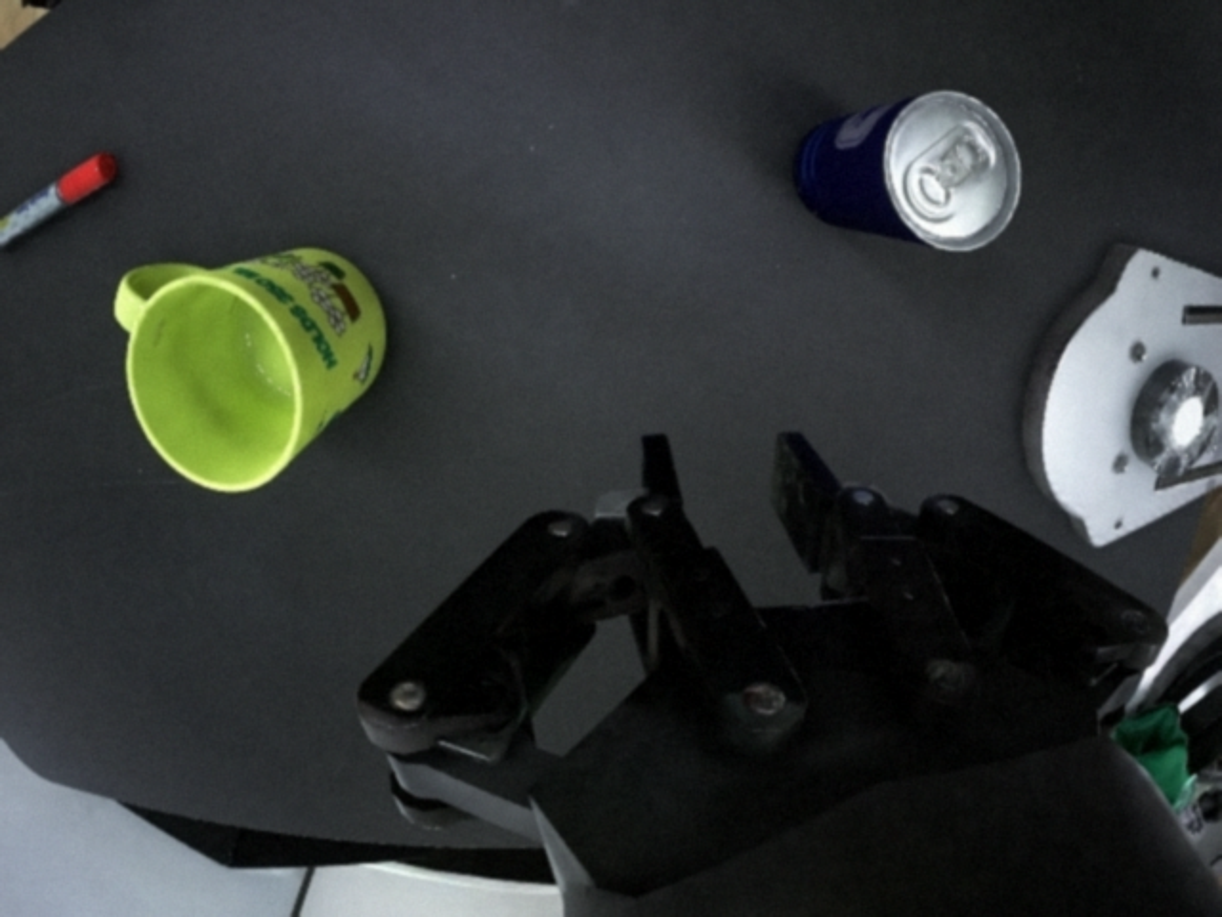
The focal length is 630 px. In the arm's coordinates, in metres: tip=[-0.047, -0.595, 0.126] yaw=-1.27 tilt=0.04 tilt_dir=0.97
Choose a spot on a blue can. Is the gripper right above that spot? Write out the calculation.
Blue can: pixel (846, 170)
Going straight down, the gripper lands at: (676, 348)
Gap right in the image ≈ 0.054 m
Gap up in the image ≈ 0.083 m
Image right, in the arm's axes = (cos(yaw), sin(yaw)) = (cos(-1.27), sin(-1.27)) = (0.296, -0.955)
Image up, in the arm's axes = (-sin(yaw), cos(yaw)) = (0.955, 0.296)
Move = gap right · image right + gap up · image up = 0.054 · (0.296, -0.955) + 0.083 · (0.955, 0.296) = (0.095, -0.027) m
Goal = tip + move = (-0.047, -0.595) + (0.095, -0.027) = (0.048, -0.622) m
Length of the move = √(0.095² + (-0.027)²) = 0.099 m
Lined up (within 0.02 m)? 0.099 ≥ 0.02, so no
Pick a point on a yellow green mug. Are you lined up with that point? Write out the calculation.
Yellow green mug: pixel (237, 342)
Going straight down, the gripper lands at: (676, 348)
Gap right in the image ≈ -0.219 m
Gap up in the image ≈ 0.022 m
Image right, in the arm's axes = (cos(yaw), sin(yaw)) = (cos(-1.27), sin(-1.27)) = (0.296, -0.955)
Image up, in the arm's axes = (-sin(yaw), cos(yaw)) = (0.955, 0.296)
Move = gap right · image right + gap up · image up = -0.219 · (0.296, -0.955) + 0.022 · (0.955, 0.296) = (-0.044, 0.216) m
Goal = tip + move = (-0.047, -0.595) + (-0.044, 0.216) = (-0.091, -0.379) m
Length of the move = √((-0.044)² + 0.216²) = 0.220 m
Lined up (within 0.02 m)? 0.220 ≥ 0.02, so no
